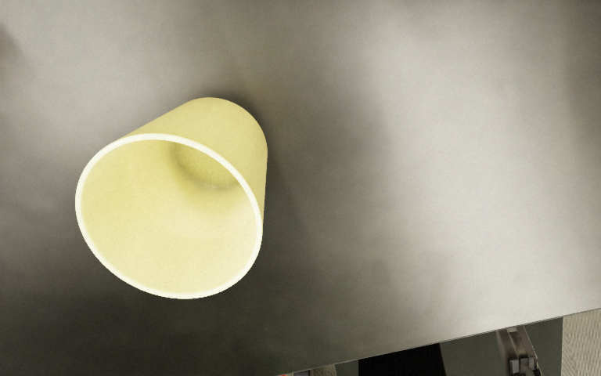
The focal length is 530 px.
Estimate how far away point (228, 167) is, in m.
0.20
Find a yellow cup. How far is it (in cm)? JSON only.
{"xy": [173, 205], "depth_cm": 27.6}
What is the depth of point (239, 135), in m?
0.23
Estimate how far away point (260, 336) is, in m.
0.35
